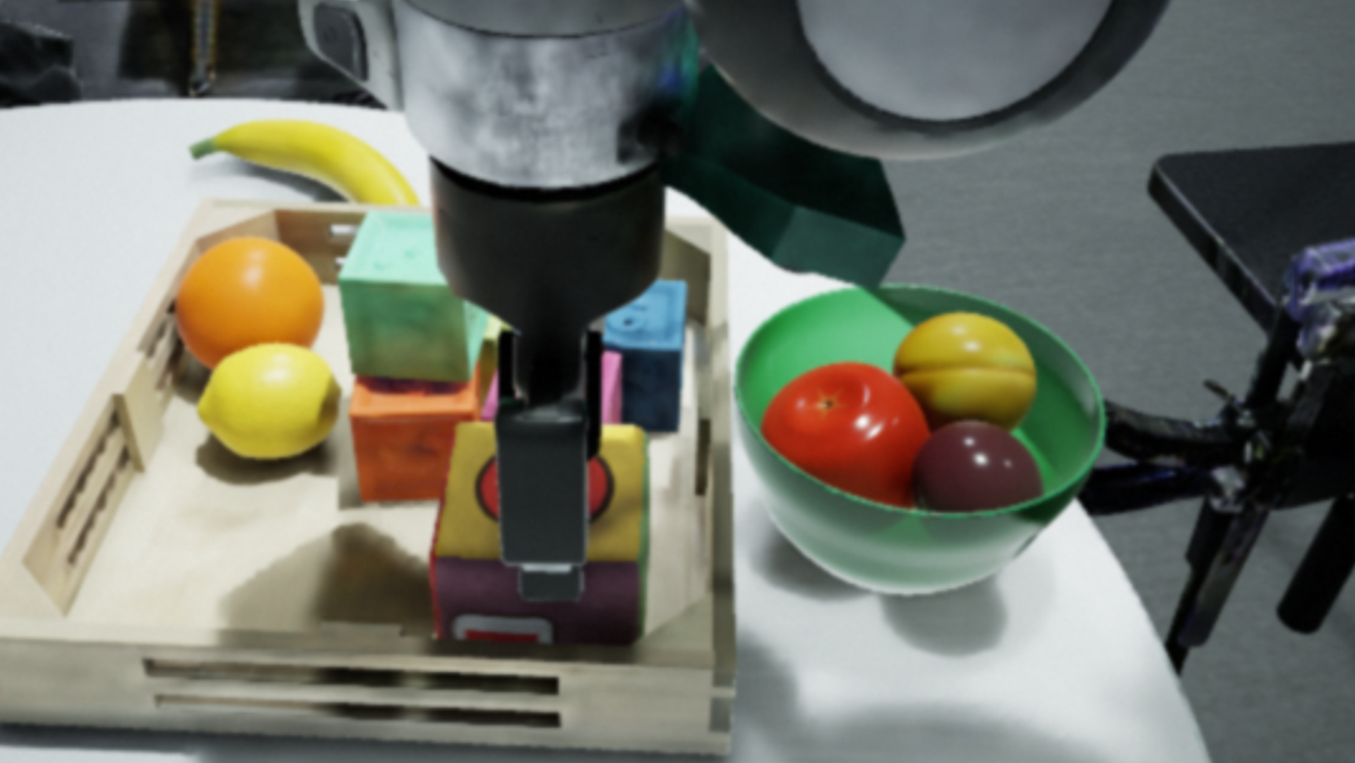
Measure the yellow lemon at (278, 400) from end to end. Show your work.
Physical size ≈ 6.2 cm
Edges: (200, 400), (341, 400)
Size in the image = 341 - 200 = 141 px
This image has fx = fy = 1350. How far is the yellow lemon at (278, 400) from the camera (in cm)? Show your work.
Depth = focal length * physical size / size in the image = 1350 * 6.2 / 141 = 59.4 cm
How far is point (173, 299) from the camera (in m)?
0.662
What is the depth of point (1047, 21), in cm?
25.5
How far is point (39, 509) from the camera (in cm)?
53.6
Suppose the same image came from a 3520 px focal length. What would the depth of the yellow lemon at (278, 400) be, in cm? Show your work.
Depth = focal length * physical size / size in the image = 3520 * 6.2 / 141 = 154.8 cm
